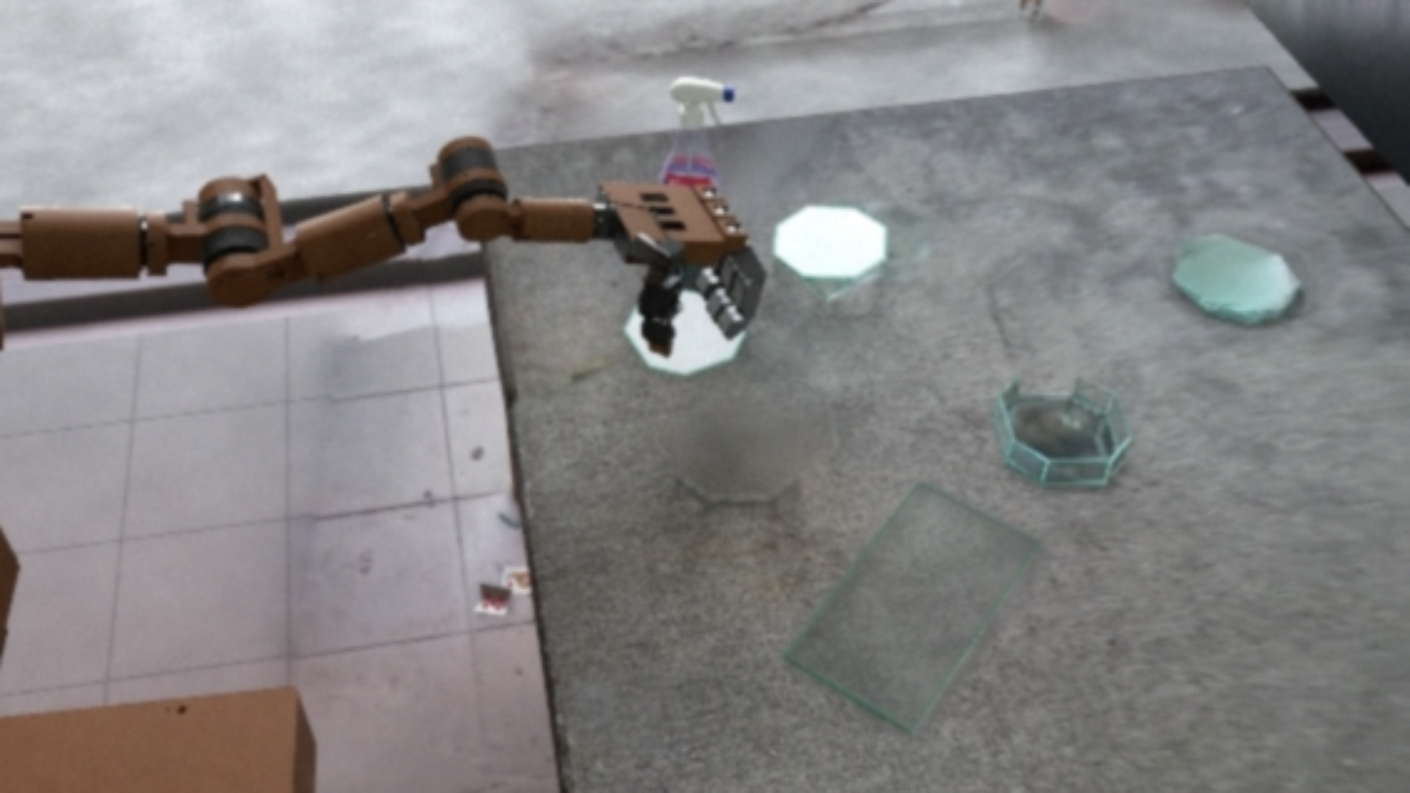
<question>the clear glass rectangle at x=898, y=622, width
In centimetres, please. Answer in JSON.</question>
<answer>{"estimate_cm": 15}</answer>
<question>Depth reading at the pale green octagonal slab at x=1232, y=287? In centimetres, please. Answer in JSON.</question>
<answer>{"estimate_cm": 184}</answer>
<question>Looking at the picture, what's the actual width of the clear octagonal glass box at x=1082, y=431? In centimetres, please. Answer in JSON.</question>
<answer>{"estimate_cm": 15}</answer>
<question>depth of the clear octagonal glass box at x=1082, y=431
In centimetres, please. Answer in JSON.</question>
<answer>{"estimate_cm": 168}</answer>
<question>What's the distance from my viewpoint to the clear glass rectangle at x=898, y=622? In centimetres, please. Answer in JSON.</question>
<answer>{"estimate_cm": 150}</answer>
